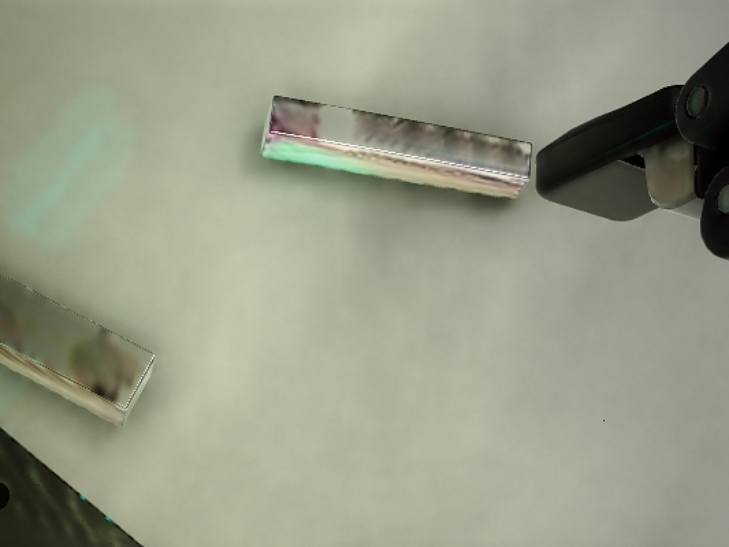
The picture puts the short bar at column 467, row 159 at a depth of 40.2 cm.
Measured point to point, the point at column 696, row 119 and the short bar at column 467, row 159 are 12.2 cm apart.
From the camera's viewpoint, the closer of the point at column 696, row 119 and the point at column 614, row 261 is the point at column 696, row 119.
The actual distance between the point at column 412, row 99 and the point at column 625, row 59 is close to 5.3 cm.
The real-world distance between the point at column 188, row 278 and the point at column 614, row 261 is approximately 9.4 cm.
